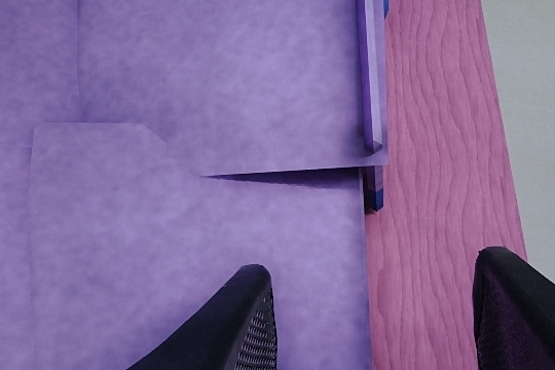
The end effector points straight at pixel <202, 226> after shifting 3.9 centimeters left and 0.3 centimeters up.
With the gripper as reference, pixel <411, 243> sits to the right.
The remaining forward travel before the fingers are even with pixel <202, 226> is 2.3 centimeters.
The forward offset of pixel <411, 243> from the gripper's fingertips along the gripper's pointing direction is 5.9 centimeters.
To bring the fingertips to pixel <137, 127>, the gripper must move 5.7 centimeters left, 2.3 centimeters up and 3.8 centimeters forward.
